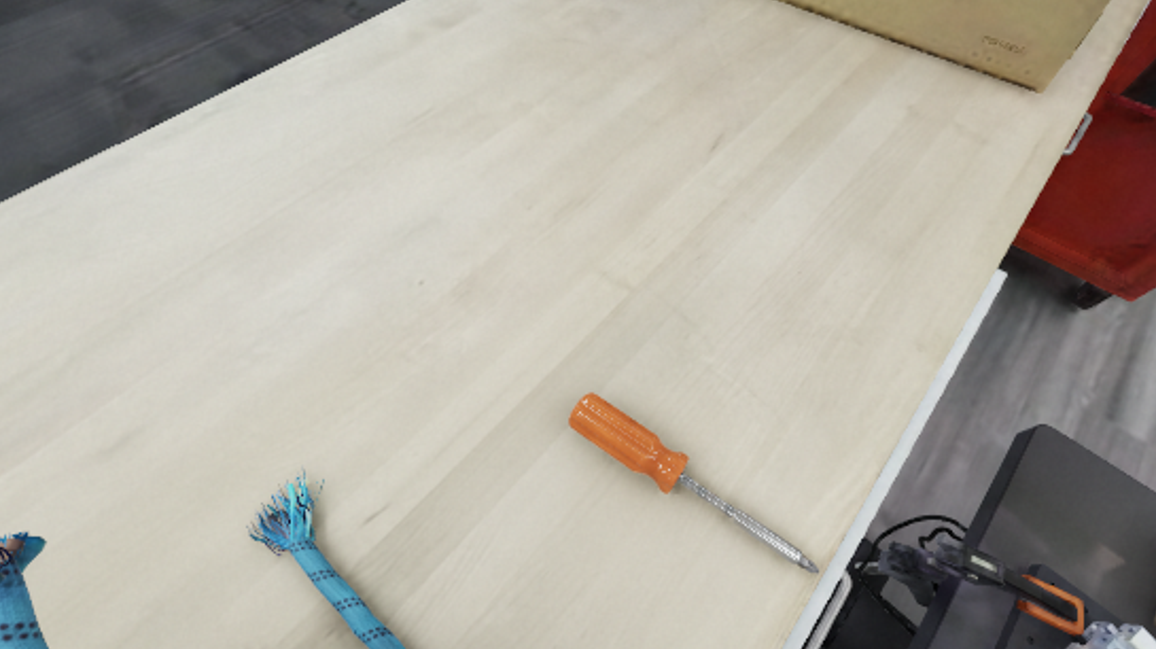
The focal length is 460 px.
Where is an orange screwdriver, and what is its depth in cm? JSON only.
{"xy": [660, 461], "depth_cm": 30.9}
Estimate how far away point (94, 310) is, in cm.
41.4
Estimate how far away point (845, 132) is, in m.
0.51
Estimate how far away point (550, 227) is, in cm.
45.0
